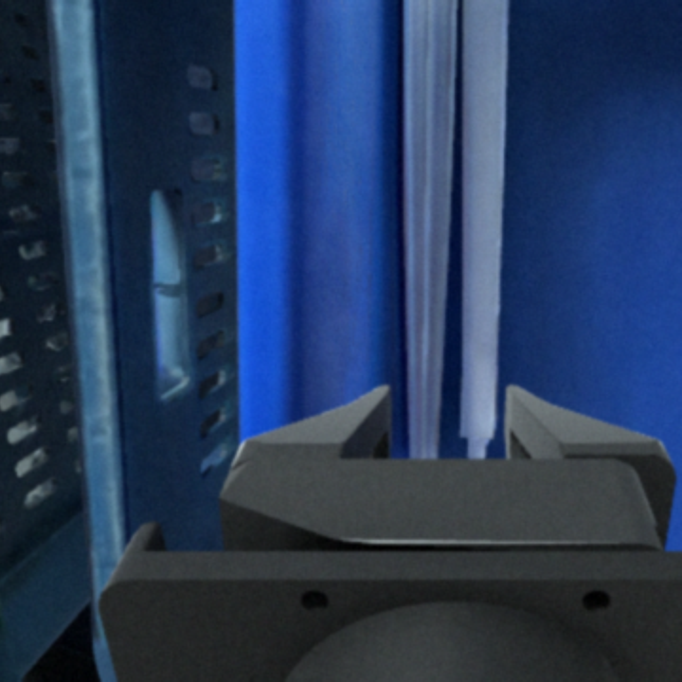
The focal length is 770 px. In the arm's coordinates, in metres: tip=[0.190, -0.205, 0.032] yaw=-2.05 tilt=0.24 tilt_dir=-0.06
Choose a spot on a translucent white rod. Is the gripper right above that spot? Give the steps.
Translucent white rod: pixel (478, 336)
Spot straight below the gripper: (464, 352)
Error right in the image ≈ 0.006 m
Error up in the image ≈ 0.010 m
Image right, in the arm's axes = (cos(yaw), sin(yaw)) = (cos(-2.05), sin(-2.05)) = (-0.461, -0.887)
Image up, in the arm's axes = (-sin(yaw), cos(yaw)) = (0.887, -0.461)
Move = error right × image right + error up × image up = 0.006 × (-0.461, -0.887) + 0.010 × (0.887, -0.461) = (0.006, -0.010) m
Goal = tip + move = (0.190, -0.205) + (0.006, -0.010) = (0.196, -0.215) m
Length of the move = √(0.006² + (-0.010)²) = 0.012 m
Lined up (within 0.02 m)? 0.012 < 0.02, so yes
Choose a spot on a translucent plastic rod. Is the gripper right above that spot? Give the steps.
Translucent plastic rod: pixel (427, 74)
Spot straight below the gripper: (464, 352)
Error right in the image ≈ -0.011 m
Error up in the image ≈ 0.092 m
Image right, in the arm's axes = (cos(yaw), sin(yaw)) = (cos(-2.05), sin(-2.05)) = (-0.461, -0.887)
Image up, in the arm's axes = (-sin(yaw), cos(yaw)) = (0.887, -0.461)
Move = error right × image right + error up × image up = -0.011 × (-0.461, -0.887) + 0.092 × (0.887, -0.461) = (0.087, -0.033) m
Goal = tip + move = (0.190, -0.205) + (0.087, -0.033) = (0.277, -0.238) m
Length of the move = √(0.087² + (-0.033)²) = 0.093 m
Lined up (within 0.02 m)? 0.093 ≥ 0.02, so no
